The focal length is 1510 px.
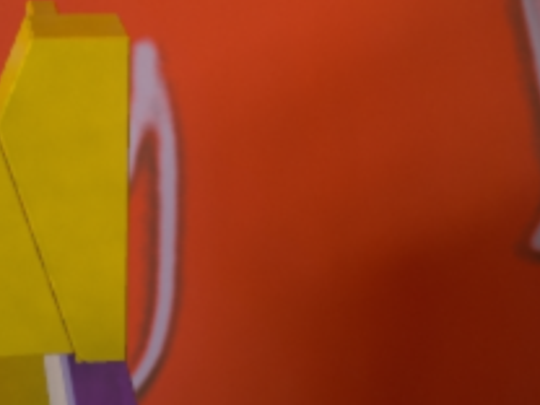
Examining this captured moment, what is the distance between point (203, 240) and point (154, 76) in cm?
4.7

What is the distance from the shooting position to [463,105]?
387 mm

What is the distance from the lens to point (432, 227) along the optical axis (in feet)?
1.308

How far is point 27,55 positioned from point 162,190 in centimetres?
22.3

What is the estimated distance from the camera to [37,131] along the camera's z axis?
6.60 inches

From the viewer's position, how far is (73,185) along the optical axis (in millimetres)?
170

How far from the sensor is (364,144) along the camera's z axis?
1.273ft

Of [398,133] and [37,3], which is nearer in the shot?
[37,3]

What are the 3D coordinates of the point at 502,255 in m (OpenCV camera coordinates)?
(0.062, 0.014, 0.404)

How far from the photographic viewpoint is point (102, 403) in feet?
0.551

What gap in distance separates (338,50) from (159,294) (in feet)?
0.264

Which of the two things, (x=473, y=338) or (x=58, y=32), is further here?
(x=473, y=338)

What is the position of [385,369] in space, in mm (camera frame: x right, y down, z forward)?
(31, 45, 412)

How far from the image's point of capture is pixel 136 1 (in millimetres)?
367

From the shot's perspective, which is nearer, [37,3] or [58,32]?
[58,32]

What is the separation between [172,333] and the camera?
0.403 m

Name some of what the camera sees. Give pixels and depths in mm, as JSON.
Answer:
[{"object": "purple case", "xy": [37, 196], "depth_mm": 170}]

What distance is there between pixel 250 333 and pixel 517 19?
0.356 feet
